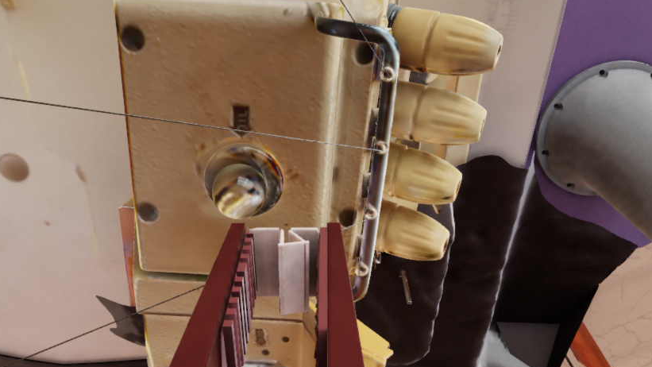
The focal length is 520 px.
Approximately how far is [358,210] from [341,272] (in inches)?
4.21

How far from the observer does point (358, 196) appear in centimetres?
23.0

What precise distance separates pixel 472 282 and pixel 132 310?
11.58 inches

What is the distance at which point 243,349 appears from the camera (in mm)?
129

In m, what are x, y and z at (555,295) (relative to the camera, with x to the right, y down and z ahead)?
(0.312, 0.151, 0.707)

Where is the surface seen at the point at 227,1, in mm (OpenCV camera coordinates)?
(-35, -65, 187)

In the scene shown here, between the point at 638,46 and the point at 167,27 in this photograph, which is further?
the point at 638,46

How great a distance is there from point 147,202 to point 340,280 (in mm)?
125

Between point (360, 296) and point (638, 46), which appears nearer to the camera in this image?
point (360, 296)

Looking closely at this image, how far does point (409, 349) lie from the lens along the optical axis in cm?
38.2

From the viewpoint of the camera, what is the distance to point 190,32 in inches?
7.52

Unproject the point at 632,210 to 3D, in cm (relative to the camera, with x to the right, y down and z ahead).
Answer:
(42.7, 3.7, 72.6)

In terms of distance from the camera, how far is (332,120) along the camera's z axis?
0.678 ft

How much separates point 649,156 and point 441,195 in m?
0.62

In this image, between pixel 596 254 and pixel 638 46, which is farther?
pixel 638 46

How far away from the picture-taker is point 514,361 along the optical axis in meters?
0.65

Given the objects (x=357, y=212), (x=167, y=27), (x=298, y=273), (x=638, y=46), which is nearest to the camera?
(x=298, y=273)

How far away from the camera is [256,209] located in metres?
0.21

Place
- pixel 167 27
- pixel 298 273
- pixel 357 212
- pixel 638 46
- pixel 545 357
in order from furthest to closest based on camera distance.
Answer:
pixel 638 46 > pixel 545 357 > pixel 357 212 > pixel 167 27 > pixel 298 273

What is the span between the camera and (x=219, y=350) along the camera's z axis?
0.11 m

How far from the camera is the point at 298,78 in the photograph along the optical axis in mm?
199

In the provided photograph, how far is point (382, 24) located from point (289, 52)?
0.04 meters

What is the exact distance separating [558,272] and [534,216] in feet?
0.32
